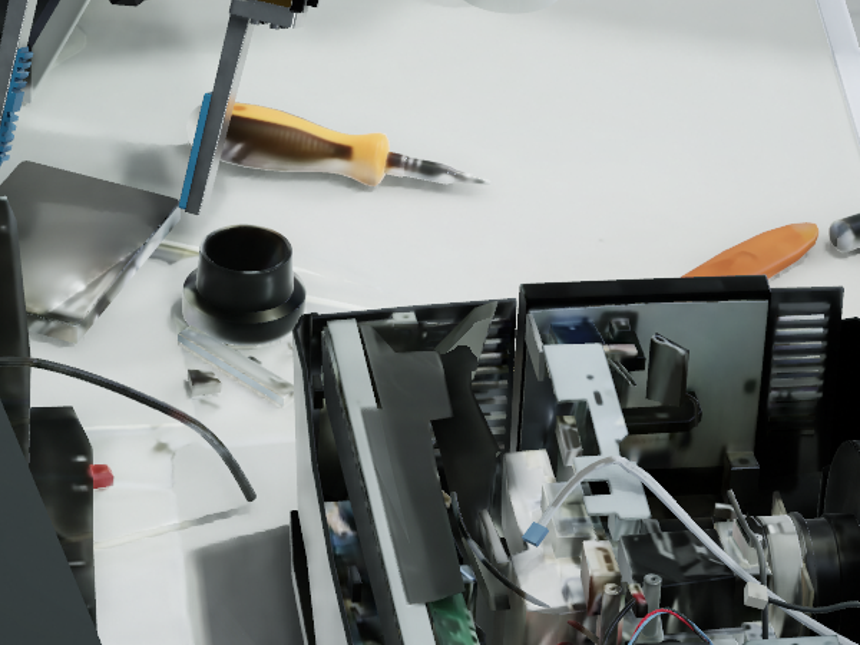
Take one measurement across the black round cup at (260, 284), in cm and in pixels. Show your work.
True size ≈ 4.7 cm
Opposite edges: (183, 284), (305, 284)
Size in pixels = 305 − 183 = 122 px
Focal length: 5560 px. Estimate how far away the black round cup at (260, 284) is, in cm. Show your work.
Depth = focal length × true size / size in pixels = 5560 × 4.7 / 122 = 214.2 cm
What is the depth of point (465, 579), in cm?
190.2
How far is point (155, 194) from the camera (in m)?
2.218
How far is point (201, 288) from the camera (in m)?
2.149
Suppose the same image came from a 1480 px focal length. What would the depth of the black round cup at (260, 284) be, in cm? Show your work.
Depth = focal length × true size / size in pixels = 1480 × 4.7 / 122 = 57.0 cm
